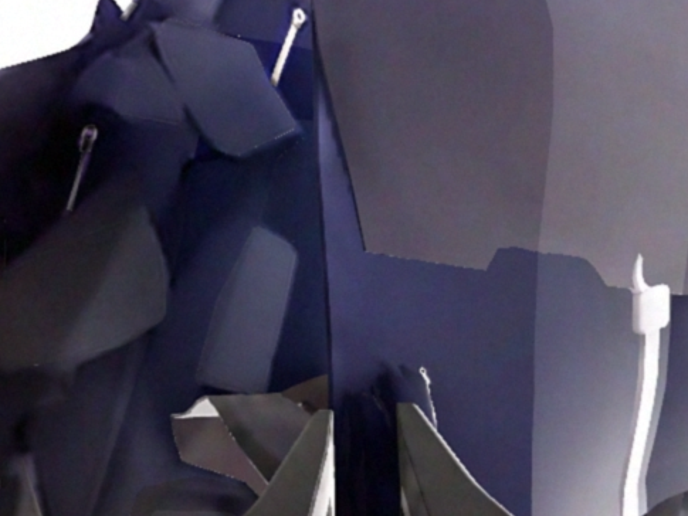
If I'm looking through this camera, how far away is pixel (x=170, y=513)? About 0.391 metres.
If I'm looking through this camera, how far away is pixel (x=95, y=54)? About 0.419 metres.
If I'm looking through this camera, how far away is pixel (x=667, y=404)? About 0.137 metres.
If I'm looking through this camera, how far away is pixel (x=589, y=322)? About 0.119 metres.
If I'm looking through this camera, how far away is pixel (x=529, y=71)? About 0.105 metres.
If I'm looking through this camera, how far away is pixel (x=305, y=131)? About 0.486 metres.
